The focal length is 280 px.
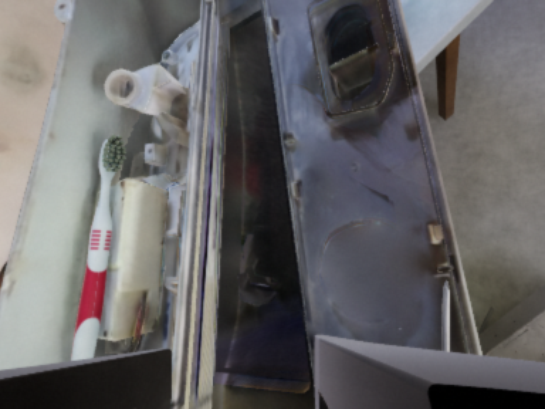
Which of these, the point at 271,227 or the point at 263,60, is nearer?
the point at 263,60

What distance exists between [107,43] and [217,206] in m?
0.177

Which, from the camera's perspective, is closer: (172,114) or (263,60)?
(172,114)

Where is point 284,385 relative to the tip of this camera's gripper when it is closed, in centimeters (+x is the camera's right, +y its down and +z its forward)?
(1.8, 10.5, 15.5)

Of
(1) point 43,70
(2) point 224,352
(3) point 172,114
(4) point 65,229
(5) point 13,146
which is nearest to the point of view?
(4) point 65,229

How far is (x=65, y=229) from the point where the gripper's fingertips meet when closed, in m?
0.203

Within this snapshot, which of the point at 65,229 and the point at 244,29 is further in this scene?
the point at 244,29

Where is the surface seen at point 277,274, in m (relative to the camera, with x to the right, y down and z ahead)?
(0.016, 0.160, 0.636)

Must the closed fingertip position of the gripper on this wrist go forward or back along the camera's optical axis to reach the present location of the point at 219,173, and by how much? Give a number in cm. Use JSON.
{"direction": "forward", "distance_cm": 16.5}

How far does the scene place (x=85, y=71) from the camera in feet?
0.787

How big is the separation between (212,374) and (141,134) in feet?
0.781

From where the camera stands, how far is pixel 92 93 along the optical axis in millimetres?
245

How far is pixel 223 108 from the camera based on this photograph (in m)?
0.253

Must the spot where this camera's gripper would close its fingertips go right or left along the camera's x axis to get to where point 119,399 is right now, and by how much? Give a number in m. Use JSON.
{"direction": "left", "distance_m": 0.020}

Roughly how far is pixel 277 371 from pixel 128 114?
28.0cm

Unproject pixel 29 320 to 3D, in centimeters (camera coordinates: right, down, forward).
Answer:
(-15.0, 7.2, 19.1)

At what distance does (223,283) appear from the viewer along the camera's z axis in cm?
49.5

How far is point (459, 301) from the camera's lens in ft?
0.520

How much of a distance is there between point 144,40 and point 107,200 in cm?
18.5

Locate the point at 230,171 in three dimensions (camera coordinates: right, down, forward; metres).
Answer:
(-0.079, -0.066, 0.569)

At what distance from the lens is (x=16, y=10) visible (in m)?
0.878

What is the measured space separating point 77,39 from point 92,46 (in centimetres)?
1.3

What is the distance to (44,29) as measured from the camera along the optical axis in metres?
0.939

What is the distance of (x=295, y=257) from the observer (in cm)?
22.1

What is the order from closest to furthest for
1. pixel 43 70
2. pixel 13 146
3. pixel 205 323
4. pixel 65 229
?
pixel 205 323 → pixel 65 229 → pixel 43 70 → pixel 13 146

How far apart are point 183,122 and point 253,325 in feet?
1.036

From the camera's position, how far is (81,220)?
9.05 inches
